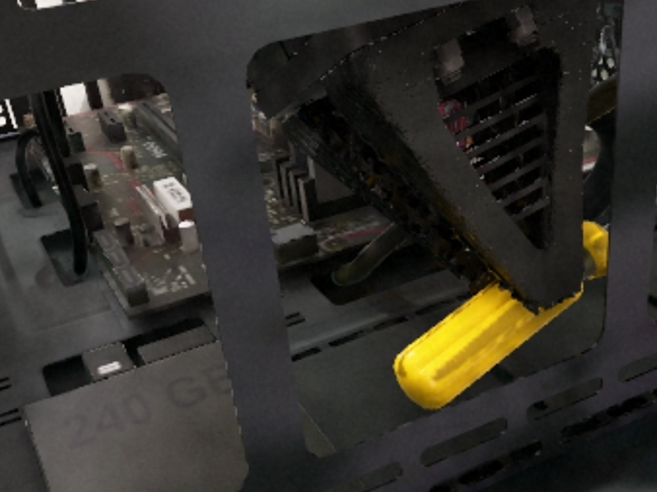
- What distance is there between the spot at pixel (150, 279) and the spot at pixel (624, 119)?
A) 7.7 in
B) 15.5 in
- A) 7.7 in
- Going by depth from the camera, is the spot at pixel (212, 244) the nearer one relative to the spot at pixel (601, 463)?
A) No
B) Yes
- B) Yes
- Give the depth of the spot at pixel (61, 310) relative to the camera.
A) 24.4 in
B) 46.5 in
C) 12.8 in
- C) 12.8 in
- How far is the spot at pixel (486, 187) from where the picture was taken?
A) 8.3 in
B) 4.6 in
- A) 8.3 in
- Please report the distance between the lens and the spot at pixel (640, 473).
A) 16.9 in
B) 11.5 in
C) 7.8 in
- C) 7.8 in
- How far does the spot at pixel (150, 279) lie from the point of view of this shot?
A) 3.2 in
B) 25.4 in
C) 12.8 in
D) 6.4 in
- C) 12.8 in
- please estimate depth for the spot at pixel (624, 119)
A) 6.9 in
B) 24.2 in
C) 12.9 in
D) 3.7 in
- A) 6.9 in
